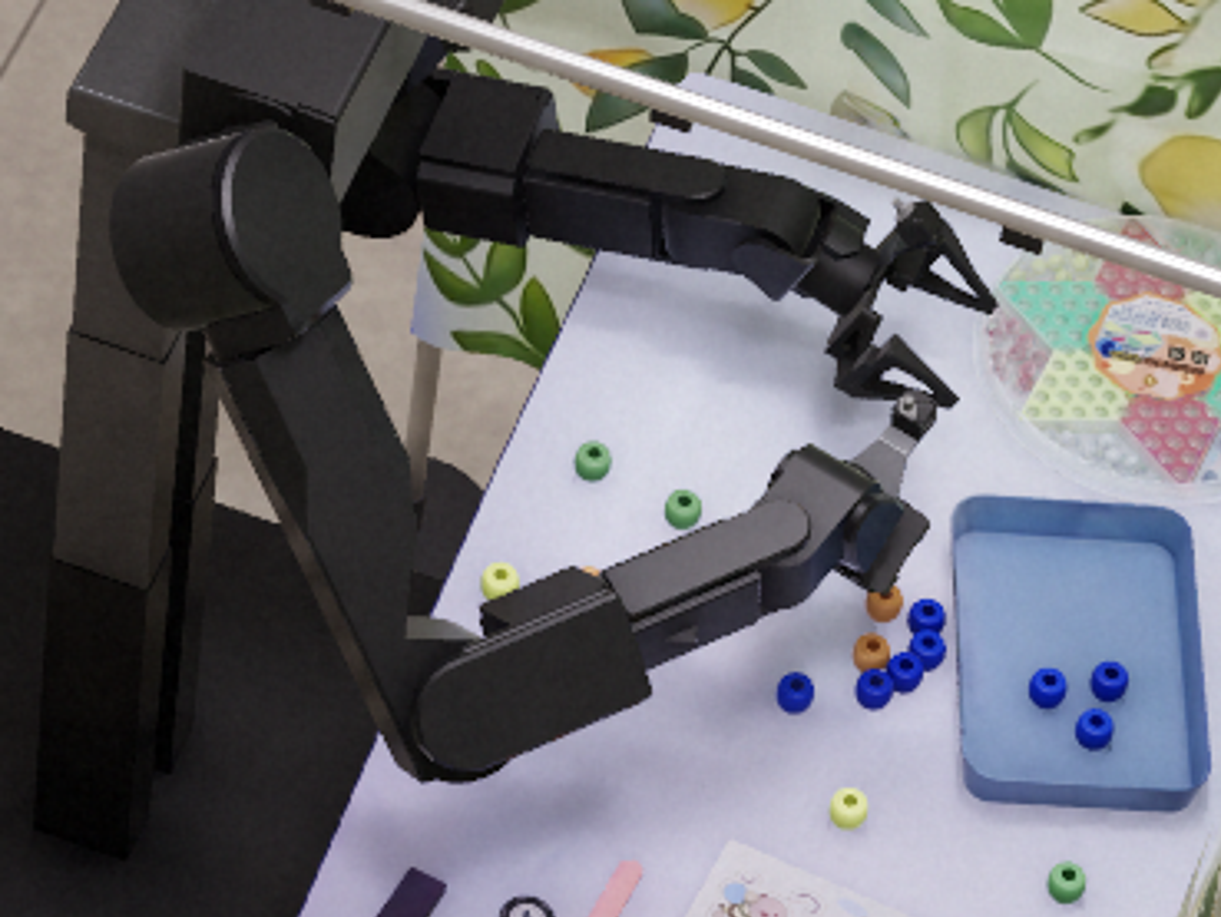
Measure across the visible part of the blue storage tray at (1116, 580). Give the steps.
Real size ~ 18.0 cm
Edge pixels: (956, 659), (1200, 647)
Apparent size = sqrt((1200 - 956)**2 + (659 - 647)**2) = 244 px
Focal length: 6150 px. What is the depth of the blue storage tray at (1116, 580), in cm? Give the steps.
Depth = focal length * real size / apparent size = 6150 * 18.0 / 244 = 453.7 cm
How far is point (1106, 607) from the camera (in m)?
4.580
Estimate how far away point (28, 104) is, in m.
5.735
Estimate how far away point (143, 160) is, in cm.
411.0
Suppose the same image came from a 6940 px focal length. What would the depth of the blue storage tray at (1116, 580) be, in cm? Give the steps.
Depth = focal length * real size / apparent size = 6940 * 18.0 / 244 = 512.0 cm
